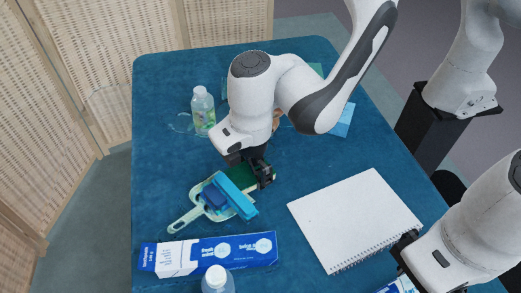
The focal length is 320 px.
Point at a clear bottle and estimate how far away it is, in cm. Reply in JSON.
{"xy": [204, 114], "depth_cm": 85.8}
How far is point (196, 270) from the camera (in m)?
0.655
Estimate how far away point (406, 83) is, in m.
2.285
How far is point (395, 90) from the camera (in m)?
2.236
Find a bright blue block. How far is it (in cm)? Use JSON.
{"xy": [228, 189], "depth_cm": 73.4}
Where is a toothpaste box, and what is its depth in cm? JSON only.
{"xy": [223, 252], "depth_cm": 66.1}
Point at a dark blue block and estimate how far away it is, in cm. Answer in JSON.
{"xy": [214, 198], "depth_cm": 74.1}
